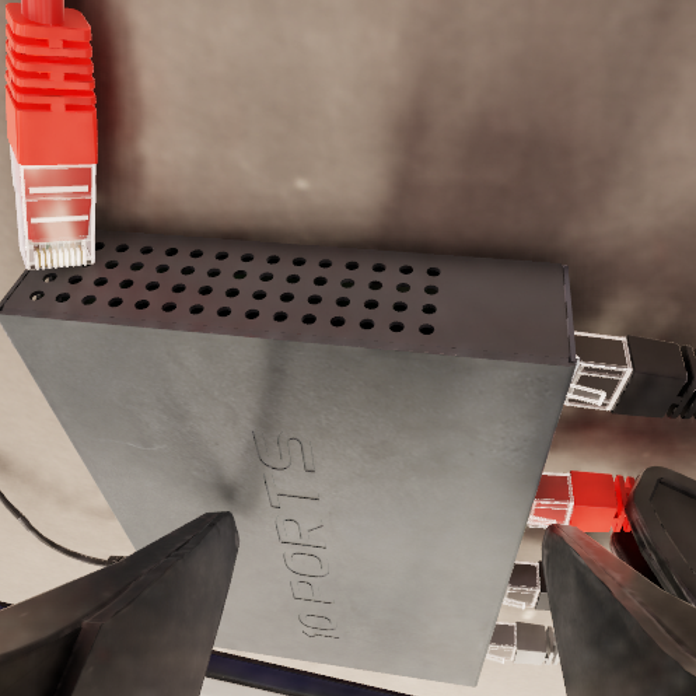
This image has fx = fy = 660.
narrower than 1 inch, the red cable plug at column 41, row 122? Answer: Yes
